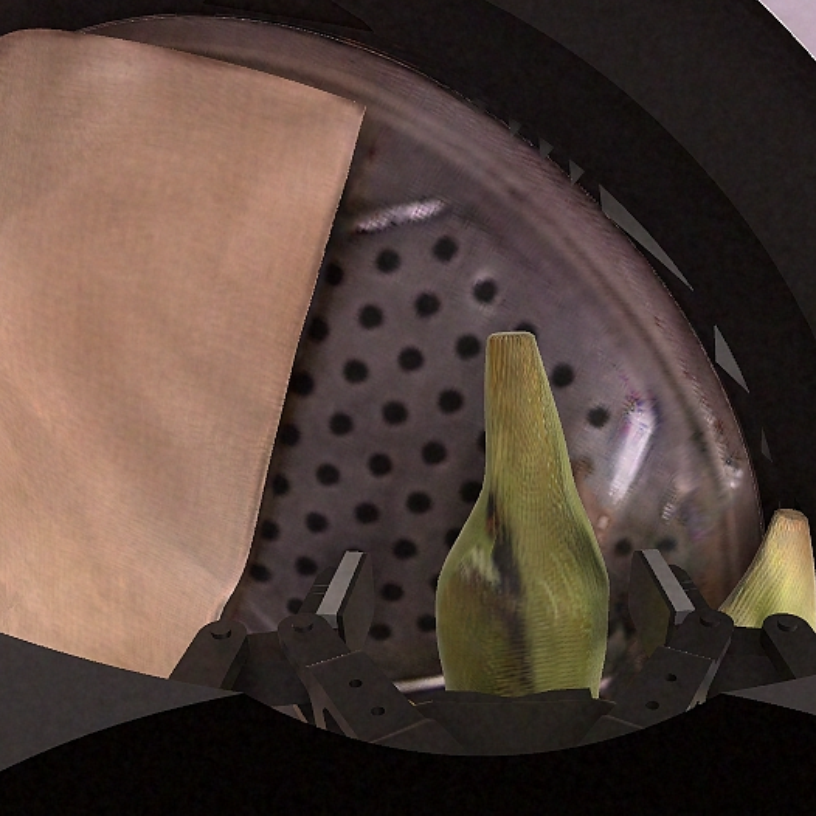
> Along the gripper's forward direction, how far do the fingertips have left to the spot at [587, 221]? Answer in a sentence.
Measured along the approach axis, the fingertips are short of the spot at [587, 221] by 1.2 centimeters.
> Along the gripper's forward direction, how far do the fingertips have left to the spot at [590, 340]? Answer in a sentence.
Measured along the approach axis, the fingertips are short of the spot at [590, 340] by 1.3 centimeters.
> what's the side-to-side gap from the fingers to the spot at [590, 340]
Answer in a sentence.
The side offset from the fingertips to the spot at [590, 340] works out to 2.6 centimeters right.
> left or right for the spot at [587, 221]
Answer in a sentence.
To bring the tool in line with the spot at [587, 221], nudge it right.
